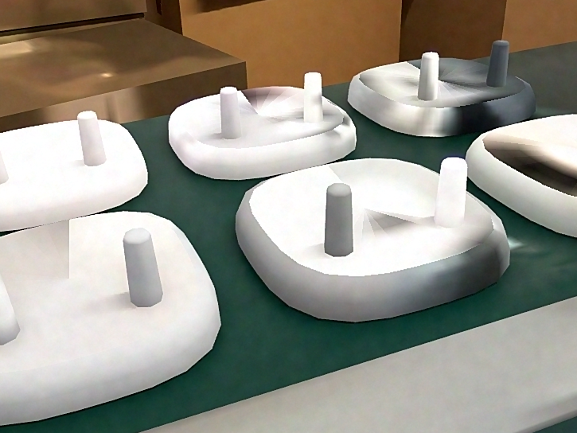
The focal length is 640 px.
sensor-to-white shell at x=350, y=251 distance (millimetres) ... 257
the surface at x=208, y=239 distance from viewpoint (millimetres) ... 301
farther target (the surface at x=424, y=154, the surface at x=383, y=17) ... surface at x=383, y=17
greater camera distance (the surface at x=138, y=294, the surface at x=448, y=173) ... surface at x=448, y=173
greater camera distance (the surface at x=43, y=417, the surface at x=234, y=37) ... surface at x=234, y=37
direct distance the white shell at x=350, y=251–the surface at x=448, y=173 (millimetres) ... 50
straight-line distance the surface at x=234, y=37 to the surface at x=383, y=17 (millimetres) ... 354
